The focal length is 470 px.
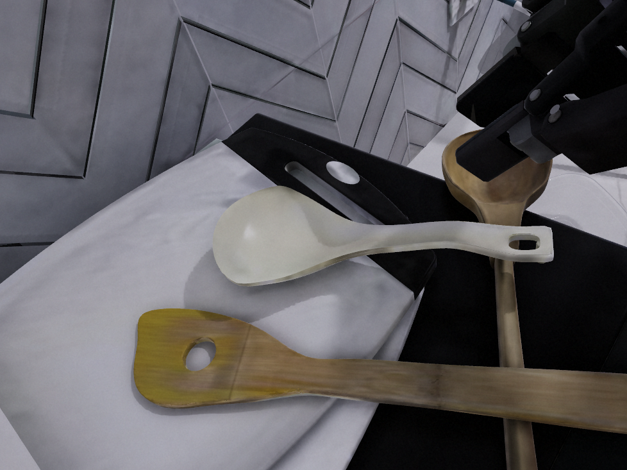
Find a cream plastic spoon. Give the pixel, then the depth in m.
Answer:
(287, 220), 0.313 m

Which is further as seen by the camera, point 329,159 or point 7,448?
point 329,159

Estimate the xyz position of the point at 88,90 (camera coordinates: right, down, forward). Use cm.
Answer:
(-17.9, -11.5, 38.9)

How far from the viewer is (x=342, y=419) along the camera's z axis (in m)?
0.239

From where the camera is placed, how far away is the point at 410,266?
27.6cm

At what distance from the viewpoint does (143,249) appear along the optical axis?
0.338m

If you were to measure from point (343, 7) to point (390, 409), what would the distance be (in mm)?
476

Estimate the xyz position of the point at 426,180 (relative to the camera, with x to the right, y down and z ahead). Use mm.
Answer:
(83, -39, 344)

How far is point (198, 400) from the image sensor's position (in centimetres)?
24.6

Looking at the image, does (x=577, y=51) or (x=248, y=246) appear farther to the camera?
(x=248, y=246)

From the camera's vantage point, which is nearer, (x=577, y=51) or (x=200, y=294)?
(x=577, y=51)

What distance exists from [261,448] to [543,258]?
0.557 feet

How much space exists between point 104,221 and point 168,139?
0.125 metres

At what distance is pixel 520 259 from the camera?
0.236m

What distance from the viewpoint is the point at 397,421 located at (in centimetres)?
23.9

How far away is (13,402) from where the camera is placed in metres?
0.280

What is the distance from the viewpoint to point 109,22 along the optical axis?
0.381 meters

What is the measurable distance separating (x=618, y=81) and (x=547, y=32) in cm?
4.5

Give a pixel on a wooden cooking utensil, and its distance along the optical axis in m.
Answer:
(564, 403), 0.202 m
